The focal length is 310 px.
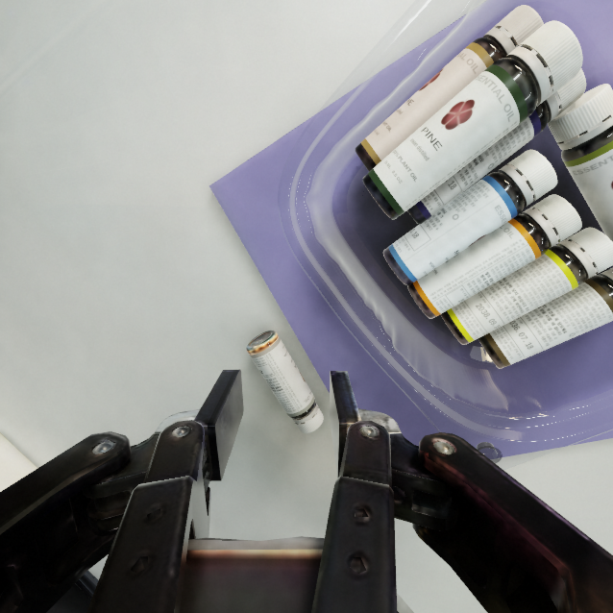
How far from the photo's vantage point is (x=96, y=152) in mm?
197

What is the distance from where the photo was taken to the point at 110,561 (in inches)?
1.92

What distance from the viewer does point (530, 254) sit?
0.15 metres

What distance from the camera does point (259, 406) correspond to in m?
0.26

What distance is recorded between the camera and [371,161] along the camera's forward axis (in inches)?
5.63

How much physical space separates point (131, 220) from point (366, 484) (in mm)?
219

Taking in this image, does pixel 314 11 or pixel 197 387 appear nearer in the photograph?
pixel 314 11

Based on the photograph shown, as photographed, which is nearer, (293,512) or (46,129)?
(46,129)

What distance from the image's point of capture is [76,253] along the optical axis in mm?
231

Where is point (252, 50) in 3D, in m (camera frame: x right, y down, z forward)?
(-0.028, -0.131, 0.159)

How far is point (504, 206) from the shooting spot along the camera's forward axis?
0.14 metres

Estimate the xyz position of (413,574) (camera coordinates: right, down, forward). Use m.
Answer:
(0.105, 0.262, 0.304)

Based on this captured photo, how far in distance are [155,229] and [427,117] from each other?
0.17 metres

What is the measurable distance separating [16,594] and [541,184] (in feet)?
0.69

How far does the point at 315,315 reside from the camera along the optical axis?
0.687 ft

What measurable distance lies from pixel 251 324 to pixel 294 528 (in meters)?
0.23

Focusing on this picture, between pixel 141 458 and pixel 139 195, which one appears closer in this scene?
pixel 141 458
